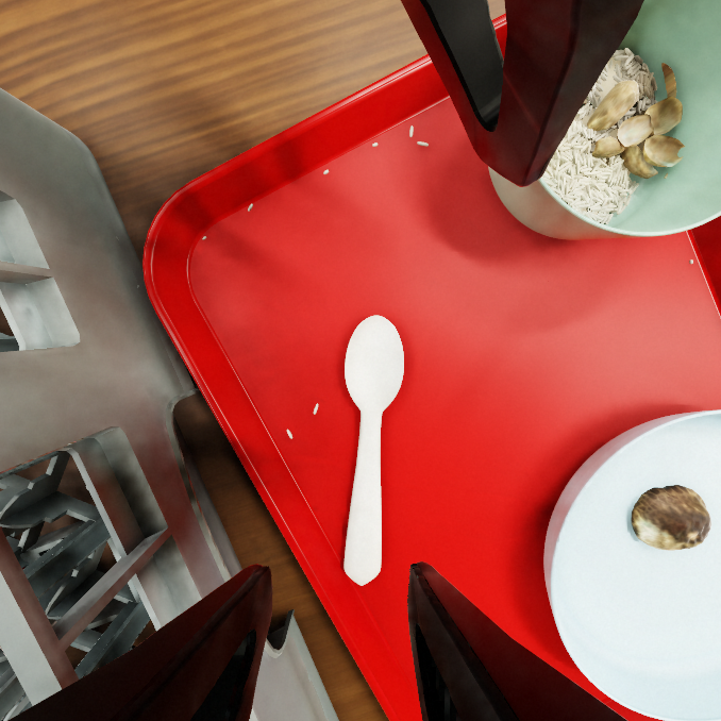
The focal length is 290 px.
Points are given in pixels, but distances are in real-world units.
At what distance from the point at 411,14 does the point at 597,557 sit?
0.879 ft

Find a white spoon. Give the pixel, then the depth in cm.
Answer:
[384,375], 16.8 cm

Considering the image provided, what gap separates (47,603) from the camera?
5.97 inches

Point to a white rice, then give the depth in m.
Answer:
(602, 129), 0.147 m

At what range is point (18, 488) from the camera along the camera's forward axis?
0.16 metres

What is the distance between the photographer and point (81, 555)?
5.67 inches

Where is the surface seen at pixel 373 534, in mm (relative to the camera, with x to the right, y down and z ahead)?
(7, 102, 176)

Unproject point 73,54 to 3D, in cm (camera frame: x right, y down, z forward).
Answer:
(-15.7, -16.8, 15.0)

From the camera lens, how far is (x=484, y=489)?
183mm

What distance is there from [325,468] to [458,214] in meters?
0.17

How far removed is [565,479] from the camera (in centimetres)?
18.4

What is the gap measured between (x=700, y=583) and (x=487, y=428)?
17.1 cm

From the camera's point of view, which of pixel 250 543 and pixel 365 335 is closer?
pixel 365 335

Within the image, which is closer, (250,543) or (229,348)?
(229,348)

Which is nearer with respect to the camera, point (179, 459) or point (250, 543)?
point (179, 459)

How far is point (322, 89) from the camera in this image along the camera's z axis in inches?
6.15

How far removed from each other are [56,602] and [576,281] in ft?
1.08

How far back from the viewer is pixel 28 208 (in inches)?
4.38

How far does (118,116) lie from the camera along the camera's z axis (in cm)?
15.4
